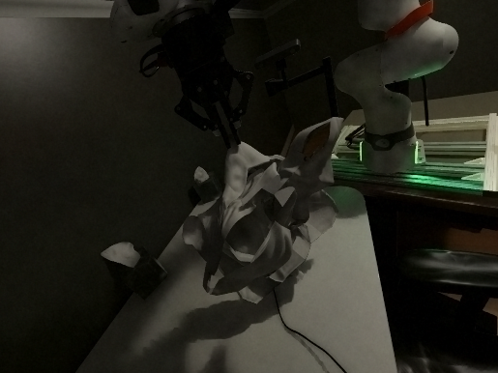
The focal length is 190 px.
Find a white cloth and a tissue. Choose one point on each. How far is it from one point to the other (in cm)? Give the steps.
White cloth: at (289, 209), depth ≈ 20.4 cm
Tissue: at (112, 252), depth ≈ 68.5 cm
Difference across the image ≈ 55.4 cm
Depth difference = 68.5 − 20.4 = 48.1 cm
Straight-line distance = √(difference across the image² + depth difference²) = √(55.4² + 48.1²) = 73.4 cm
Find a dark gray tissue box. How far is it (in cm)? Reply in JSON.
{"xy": [137, 281], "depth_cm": 65.4}
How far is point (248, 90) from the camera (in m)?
0.268
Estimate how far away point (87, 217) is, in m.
0.648
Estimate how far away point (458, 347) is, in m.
0.484
